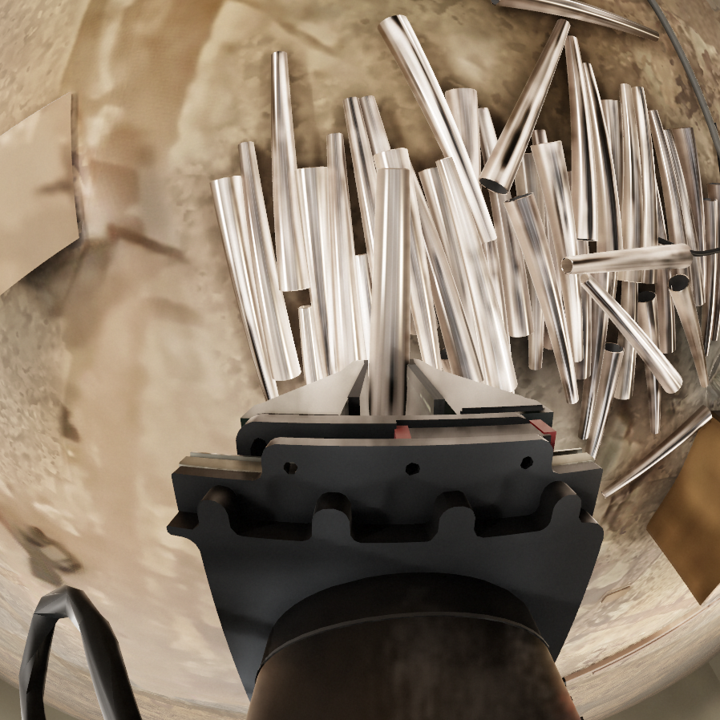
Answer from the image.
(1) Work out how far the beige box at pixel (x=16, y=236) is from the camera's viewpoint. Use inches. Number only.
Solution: 8.1
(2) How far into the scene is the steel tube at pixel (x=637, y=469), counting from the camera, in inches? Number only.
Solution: 12.9
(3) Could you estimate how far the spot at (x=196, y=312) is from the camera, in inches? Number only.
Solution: 10.0
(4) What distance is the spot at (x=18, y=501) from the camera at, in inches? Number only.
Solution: 13.1
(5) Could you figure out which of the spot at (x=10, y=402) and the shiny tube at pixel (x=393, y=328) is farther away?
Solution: spot at (x=10, y=402)
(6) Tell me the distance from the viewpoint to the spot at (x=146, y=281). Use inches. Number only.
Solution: 9.6
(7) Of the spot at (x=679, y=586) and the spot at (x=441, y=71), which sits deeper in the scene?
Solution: spot at (x=679, y=586)
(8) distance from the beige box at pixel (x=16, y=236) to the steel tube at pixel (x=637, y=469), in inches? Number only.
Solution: 24.3
